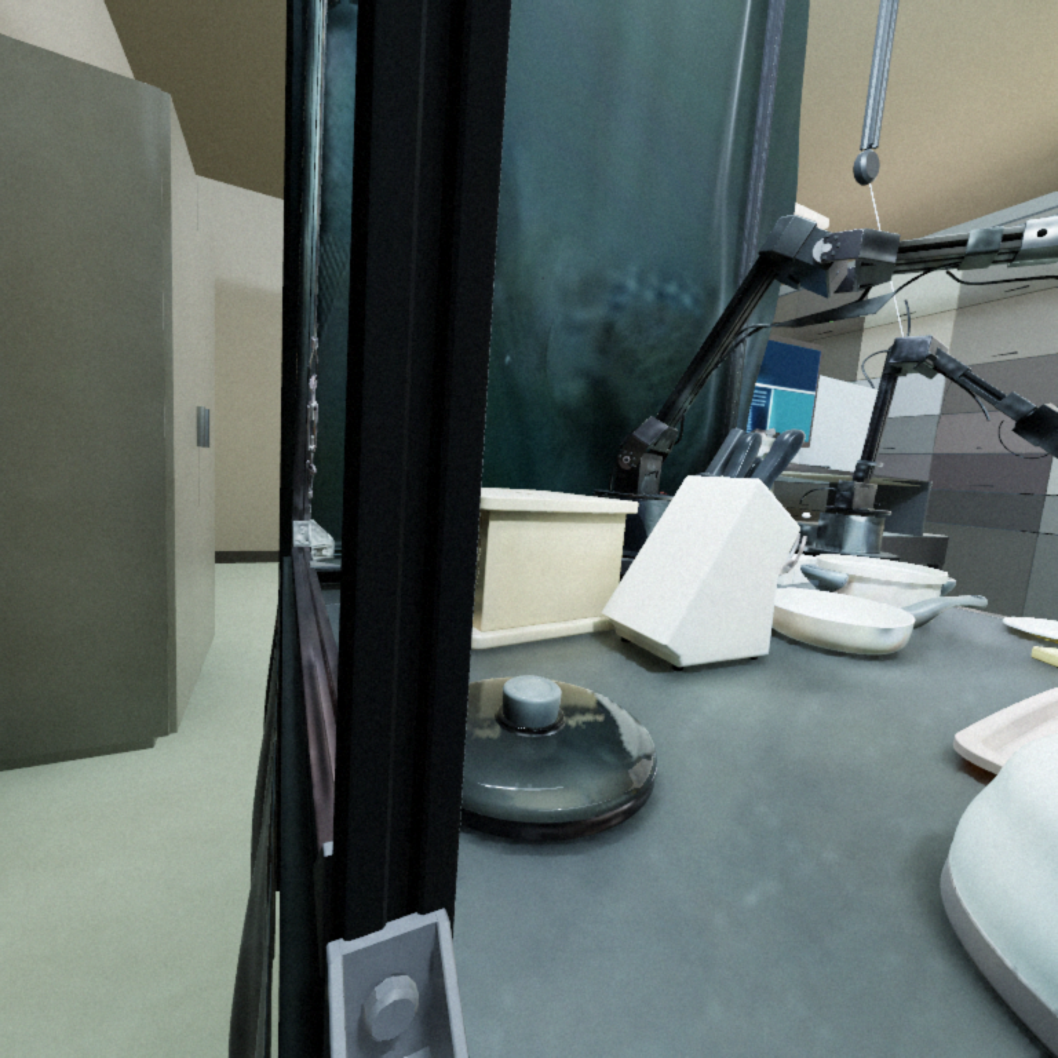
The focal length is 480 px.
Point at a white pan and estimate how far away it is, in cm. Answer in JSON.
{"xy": [817, 628], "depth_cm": 39.4}
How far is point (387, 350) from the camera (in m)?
0.07
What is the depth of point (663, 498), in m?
0.63
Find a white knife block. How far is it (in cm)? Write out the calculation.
Position in the image: (711, 553)
Edges: (667, 661), (772, 493)
Span in pixels = sqrt((772 - 667)^2 + (661 - 493)^2) = 198 px
True span: about 14.1 cm
Depth = focal length * true span / span in pixels = 480 * 14.1 / 198 = 34.2 cm
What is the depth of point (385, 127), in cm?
6.7
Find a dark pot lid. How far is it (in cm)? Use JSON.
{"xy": [524, 774], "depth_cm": 18.2}
